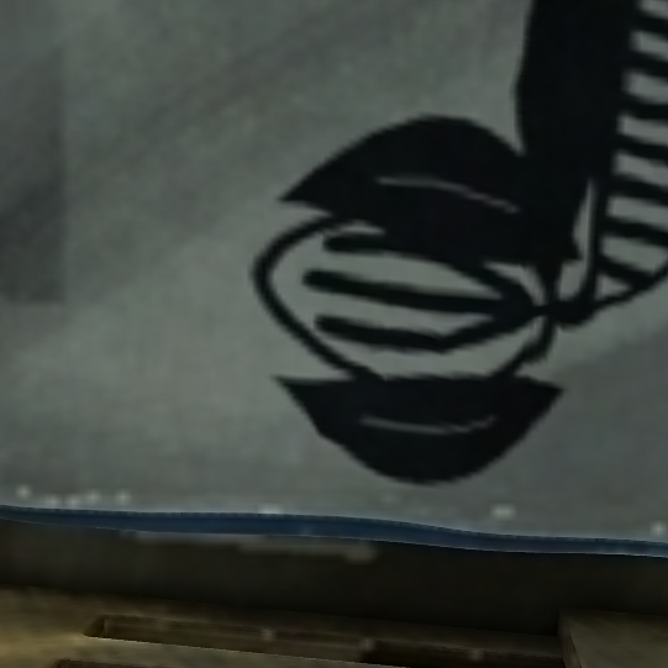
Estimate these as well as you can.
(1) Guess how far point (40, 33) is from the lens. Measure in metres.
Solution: 0.098 m
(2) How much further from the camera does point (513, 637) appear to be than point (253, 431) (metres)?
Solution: 0.076 m
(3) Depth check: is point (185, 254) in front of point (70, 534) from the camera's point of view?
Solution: yes
